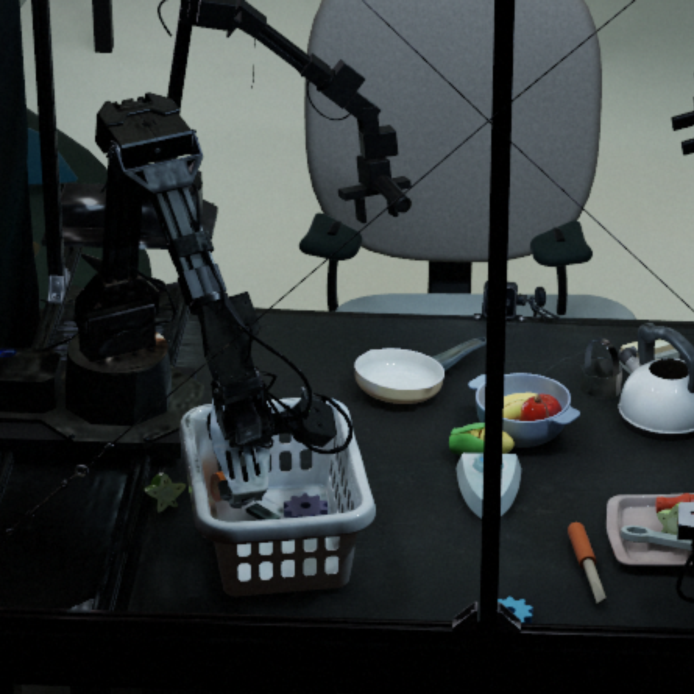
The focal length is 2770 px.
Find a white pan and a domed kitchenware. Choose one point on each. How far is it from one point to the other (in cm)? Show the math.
White pan: at (406, 387), depth ~ 356.9 cm
Domed kitchenware: at (682, 404), depth ~ 346.0 cm
Gap across the image ~ 34.8 cm
Depth gap = 356.9 - 346.0 = 10.9 cm
Straight-line distance = sqrt(gap across the image**2 + depth gap**2) = sqrt(34.8**2 + 10.9**2) = 36.5 cm
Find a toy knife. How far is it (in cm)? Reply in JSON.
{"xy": [588, 559], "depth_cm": 321.5}
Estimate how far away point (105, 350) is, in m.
3.388
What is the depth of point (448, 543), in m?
3.267
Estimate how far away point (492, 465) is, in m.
2.980
